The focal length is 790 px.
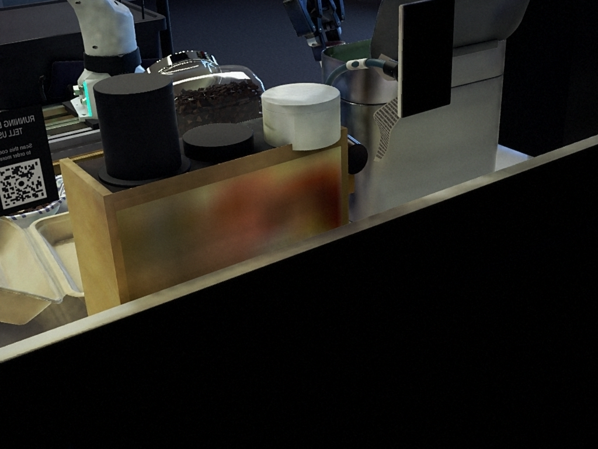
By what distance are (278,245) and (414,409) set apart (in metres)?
0.409

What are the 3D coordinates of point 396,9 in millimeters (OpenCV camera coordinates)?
(110, -241, 890)

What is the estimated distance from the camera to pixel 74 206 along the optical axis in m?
0.741

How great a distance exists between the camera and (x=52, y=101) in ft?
6.478

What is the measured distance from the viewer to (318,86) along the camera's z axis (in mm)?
792

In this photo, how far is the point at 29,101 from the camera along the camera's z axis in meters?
1.839

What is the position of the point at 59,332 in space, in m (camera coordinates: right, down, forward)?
(-0.199, 0.089, 0.656)

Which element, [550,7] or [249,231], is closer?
[249,231]

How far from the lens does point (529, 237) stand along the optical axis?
0.969m

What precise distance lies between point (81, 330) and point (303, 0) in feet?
2.213

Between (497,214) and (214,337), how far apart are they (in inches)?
14.84

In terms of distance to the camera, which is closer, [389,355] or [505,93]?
[389,355]

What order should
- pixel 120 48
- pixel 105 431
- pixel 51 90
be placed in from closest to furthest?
pixel 105 431
pixel 120 48
pixel 51 90

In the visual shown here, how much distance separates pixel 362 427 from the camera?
1.025 metres

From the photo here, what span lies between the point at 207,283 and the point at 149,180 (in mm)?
106

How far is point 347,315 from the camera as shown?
829 mm

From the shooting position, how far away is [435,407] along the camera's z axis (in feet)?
3.510
